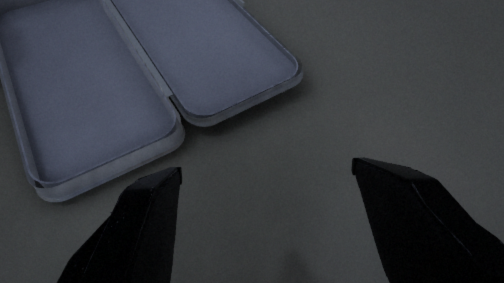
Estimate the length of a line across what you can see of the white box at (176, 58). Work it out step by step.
True span ≈ 18.5 cm
Edge pixels: (8, 105), (271, 33)
Span in pixels = √((271 - 8)² + (105 - 33)²) = 273 px
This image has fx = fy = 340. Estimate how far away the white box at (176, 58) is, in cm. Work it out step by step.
Distance from the camera = focal length × true span / span in pixels = 340 × 18.5 / 273 = 23.0 cm
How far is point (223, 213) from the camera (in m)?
0.182
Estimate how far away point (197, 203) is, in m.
0.186
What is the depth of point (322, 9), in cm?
30.4
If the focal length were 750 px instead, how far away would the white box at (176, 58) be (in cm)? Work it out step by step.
Distance from the camera = focal length × true span / span in pixels = 750 × 18.5 / 273 = 50.8 cm
